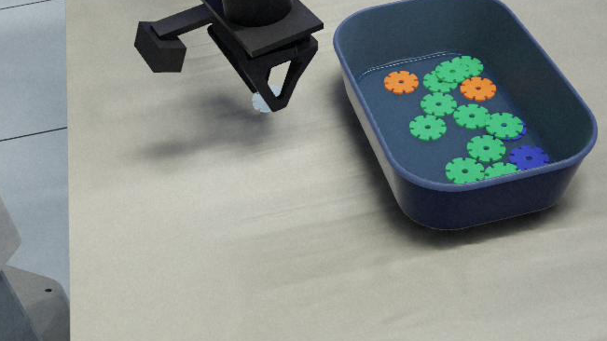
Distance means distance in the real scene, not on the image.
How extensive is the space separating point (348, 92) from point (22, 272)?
0.643 metres

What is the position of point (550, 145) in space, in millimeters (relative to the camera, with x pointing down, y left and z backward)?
(-21, -212, -678)

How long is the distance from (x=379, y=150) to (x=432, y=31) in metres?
0.184

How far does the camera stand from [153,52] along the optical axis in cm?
60.3

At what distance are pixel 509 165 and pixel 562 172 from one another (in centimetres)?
7.6

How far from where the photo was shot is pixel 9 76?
2057 mm

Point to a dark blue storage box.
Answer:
(424, 34)

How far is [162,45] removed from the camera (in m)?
0.600

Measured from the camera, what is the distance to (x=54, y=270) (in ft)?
5.205

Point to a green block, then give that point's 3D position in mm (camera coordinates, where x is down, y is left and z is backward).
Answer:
[463, 111], at (-55, -148, -724)

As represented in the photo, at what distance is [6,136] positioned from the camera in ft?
6.199

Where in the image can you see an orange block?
(485, 87)

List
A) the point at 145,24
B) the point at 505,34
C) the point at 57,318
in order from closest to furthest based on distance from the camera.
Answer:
the point at 145,24, the point at 505,34, the point at 57,318

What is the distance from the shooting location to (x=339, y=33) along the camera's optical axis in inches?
28.36

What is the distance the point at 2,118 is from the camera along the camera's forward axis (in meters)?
1.938

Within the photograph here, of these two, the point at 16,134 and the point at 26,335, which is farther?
the point at 16,134

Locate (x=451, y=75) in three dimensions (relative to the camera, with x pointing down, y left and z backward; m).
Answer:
(-0.092, -0.143, -0.757)

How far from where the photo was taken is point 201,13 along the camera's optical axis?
619 millimetres

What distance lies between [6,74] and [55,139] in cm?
33.2

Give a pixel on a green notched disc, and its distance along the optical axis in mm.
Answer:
[422,134], 706 mm

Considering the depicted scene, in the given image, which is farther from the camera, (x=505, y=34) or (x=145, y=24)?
(x=505, y=34)
